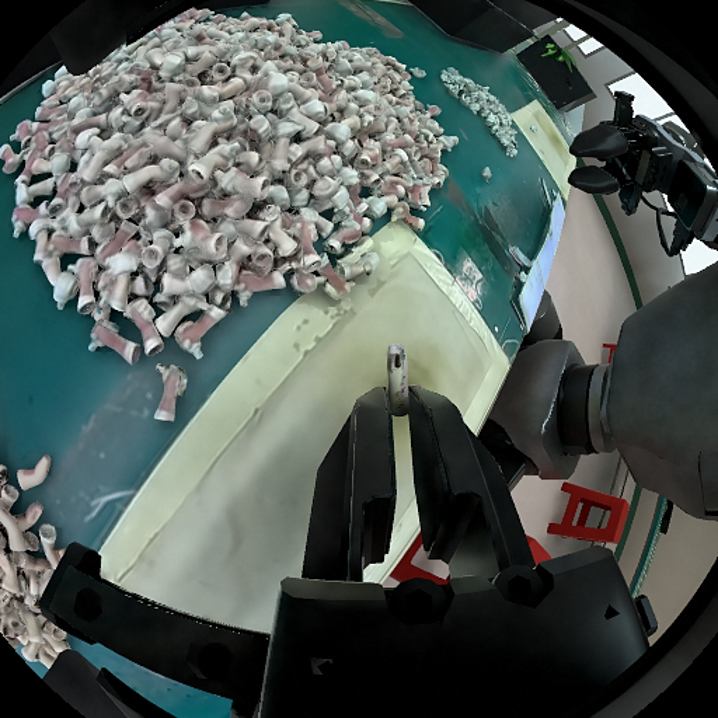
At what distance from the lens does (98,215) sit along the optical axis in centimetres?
8.3

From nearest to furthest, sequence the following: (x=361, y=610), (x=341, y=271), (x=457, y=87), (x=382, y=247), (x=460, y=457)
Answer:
(x=361, y=610), (x=460, y=457), (x=341, y=271), (x=382, y=247), (x=457, y=87)

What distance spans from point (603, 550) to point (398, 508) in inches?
5.91

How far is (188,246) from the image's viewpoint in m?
0.10

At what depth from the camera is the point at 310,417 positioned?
0.456ft

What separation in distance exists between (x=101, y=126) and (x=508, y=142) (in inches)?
14.26

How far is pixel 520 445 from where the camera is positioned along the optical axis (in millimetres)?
250

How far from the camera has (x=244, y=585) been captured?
0.11 meters

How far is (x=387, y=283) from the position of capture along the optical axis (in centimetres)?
16.6

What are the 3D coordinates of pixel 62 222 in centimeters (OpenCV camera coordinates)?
(-12.2, -5.6, 7.7)

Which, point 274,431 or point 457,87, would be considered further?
point 457,87

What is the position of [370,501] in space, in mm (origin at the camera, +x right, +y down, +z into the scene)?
(2, 24, 49)

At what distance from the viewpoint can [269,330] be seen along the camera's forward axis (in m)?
0.14

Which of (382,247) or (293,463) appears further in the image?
(382,247)

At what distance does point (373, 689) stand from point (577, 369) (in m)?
0.31

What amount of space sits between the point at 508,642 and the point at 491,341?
0.703ft

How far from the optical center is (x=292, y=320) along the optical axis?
0.14 metres
